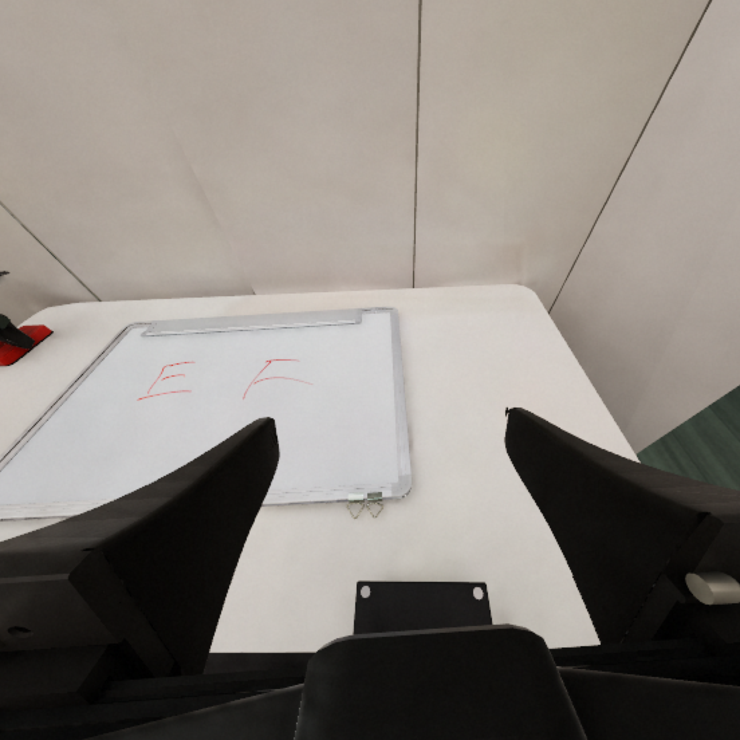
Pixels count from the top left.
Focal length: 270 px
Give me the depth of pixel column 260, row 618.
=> I'd say 27.6 cm.
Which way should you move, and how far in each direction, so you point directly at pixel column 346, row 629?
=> 4.6 cm to the left and 27.0 cm down to line up with pixel column 346, row 629.
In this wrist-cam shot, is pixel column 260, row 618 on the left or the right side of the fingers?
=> Easy: left.
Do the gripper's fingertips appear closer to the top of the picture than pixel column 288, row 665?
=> Yes.
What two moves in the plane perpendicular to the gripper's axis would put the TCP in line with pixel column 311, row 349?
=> The alignment correction needed for pixel column 311, row 349 in the gripper's frame is 14.2 cm to the left and 9.2 cm down.
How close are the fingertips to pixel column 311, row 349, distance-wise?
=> Around 43.8 cm, I'd say.
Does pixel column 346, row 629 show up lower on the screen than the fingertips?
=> Yes.
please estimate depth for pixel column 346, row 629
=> It's about 26.8 cm away.
